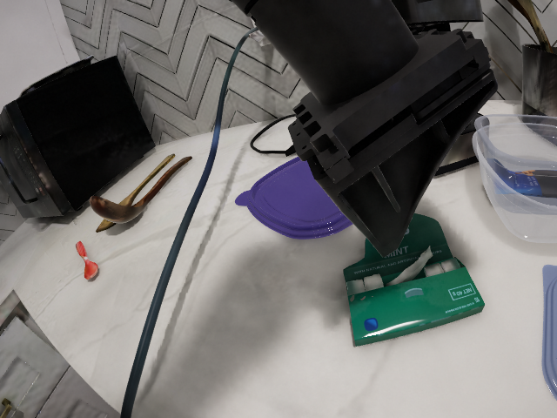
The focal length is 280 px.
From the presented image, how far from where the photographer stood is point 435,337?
0.148 metres

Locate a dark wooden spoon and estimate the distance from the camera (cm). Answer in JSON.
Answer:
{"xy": [126, 212], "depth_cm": 38.9}

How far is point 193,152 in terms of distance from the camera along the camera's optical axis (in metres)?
0.634

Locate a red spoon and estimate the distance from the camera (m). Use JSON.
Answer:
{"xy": [92, 266], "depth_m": 0.340}

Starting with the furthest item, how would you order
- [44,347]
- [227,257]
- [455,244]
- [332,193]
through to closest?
[44,347] > [227,257] > [455,244] > [332,193]

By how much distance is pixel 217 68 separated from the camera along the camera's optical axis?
2.032 ft

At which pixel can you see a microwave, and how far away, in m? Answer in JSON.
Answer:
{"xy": [42, 125], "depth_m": 0.454}

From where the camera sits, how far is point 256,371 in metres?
0.169

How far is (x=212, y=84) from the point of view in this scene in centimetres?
65.3

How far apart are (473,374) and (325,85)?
0.589ft

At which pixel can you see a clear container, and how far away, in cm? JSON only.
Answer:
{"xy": [532, 225], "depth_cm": 15.4}

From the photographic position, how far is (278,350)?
179 mm

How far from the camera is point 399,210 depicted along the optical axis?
14.5 centimetres

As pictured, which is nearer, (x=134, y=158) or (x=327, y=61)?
(x=327, y=61)

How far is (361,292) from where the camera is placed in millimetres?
184

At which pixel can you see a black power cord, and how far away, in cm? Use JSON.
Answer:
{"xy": [291, 150], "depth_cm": 43.5}

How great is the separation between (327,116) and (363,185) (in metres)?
0.044

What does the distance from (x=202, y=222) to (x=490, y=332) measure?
1.088 feet

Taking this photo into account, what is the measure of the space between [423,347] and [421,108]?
0.467 feet

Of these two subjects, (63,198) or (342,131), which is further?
(63,198)

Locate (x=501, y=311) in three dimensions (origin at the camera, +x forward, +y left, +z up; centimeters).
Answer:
(14.0, -15.5, -7.1)

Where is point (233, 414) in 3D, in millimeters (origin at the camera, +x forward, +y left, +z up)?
(145, 29, -133)
